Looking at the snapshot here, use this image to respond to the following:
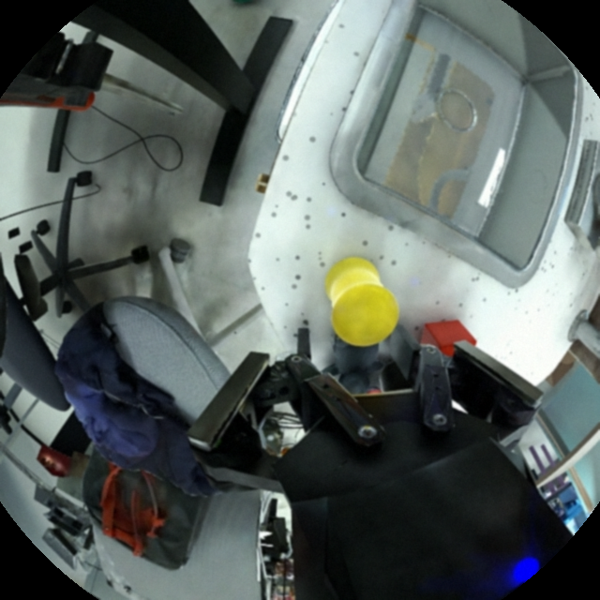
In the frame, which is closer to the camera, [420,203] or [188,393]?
[420,203]

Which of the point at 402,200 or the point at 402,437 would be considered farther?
the point at 402,200

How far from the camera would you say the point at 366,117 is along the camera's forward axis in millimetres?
103

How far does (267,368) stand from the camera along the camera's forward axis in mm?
111

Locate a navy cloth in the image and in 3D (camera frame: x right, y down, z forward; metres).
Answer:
(172, 444), at (-0.244, 0.279, 0.379)

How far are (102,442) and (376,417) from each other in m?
0.53

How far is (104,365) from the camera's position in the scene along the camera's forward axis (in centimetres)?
29.8

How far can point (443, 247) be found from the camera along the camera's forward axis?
0.443 feet

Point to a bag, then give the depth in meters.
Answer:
(159, 533), 0.278 meters

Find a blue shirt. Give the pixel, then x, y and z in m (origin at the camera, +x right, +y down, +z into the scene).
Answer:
[130, 433], at (-0.320, 0.253, 0.347)

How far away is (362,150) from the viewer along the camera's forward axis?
0.17m

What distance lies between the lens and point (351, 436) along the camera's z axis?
6.6 centimetres

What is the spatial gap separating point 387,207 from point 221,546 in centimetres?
63.2

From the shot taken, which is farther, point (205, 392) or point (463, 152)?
point (205, 392)

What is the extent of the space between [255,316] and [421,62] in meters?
0.64

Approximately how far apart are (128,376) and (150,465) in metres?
0.20

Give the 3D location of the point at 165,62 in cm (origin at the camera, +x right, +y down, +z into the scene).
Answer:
(-18.4, -32.5, 19.2)

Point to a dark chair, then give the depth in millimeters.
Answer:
(32,364), 290 millimeters

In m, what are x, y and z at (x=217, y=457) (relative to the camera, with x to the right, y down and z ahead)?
(-0.025, 0.049, 0.064)

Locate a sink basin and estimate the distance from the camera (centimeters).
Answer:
(437, 142), 16.0 centimeters

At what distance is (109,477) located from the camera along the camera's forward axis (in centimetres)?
31.9

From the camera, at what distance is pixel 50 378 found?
1.032 feet
